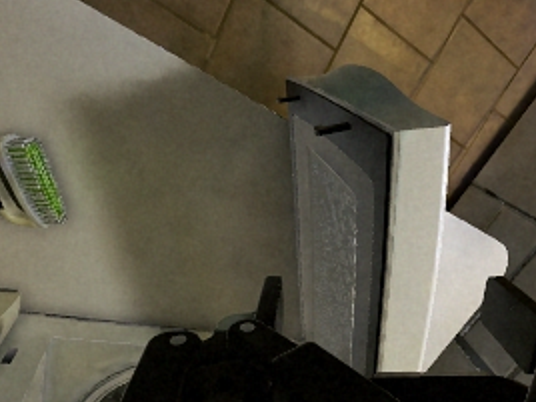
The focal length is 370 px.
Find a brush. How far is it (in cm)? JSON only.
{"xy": [49, 207], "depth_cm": 42.0}
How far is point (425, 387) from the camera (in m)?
0.09
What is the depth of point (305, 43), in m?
1.12
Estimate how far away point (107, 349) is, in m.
0.51
